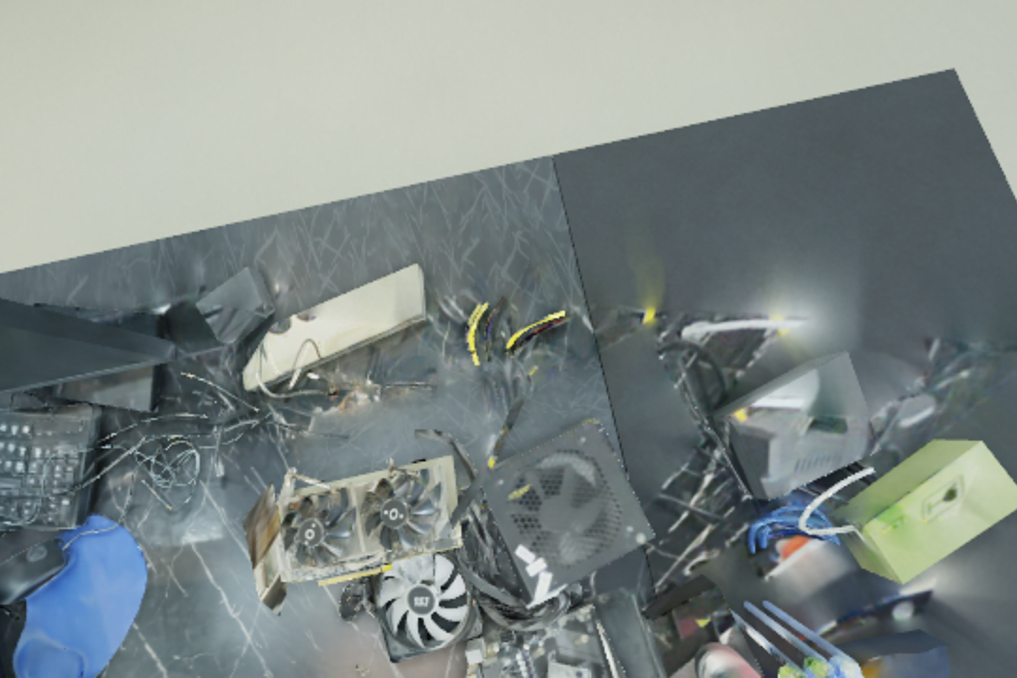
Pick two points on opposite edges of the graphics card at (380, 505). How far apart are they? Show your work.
Real size ≈ 26.4 cm
Opposite edges: (249, 555), (455, 477)
Size in pixels = sqrt((455 - 249)^2 + (555 - 477)^2) = 220 px
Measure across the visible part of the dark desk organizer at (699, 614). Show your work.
Real size ≈ 10.1 cm
Opposite edges: (657, 663), (737, 623)
Size in pixels = sqrt((737 - 657)^2 + (663 - 623)^2) = 89 px
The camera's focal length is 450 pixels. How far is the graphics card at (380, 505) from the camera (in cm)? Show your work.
Distance = focal length * real size / size in pixels = 450 * 26.4 / 220 = 54.0 cm
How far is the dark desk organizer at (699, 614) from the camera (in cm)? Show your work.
Distance = focal length * real size / size in pixels = 450 * 10.1 / 89 = 51.1 cm
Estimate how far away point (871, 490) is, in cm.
54.6
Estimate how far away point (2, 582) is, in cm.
61.7
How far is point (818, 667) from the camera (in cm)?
39.6
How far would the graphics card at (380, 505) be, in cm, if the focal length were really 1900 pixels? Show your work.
Distance = focal length * real size / size in pixels = 1900 * 26.4 / 220 = 228.0 cm
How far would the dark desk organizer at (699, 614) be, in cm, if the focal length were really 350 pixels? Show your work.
Distance = focal length * real size / size in pixels = 350 * 10.1 / 89 = 39.7 cm
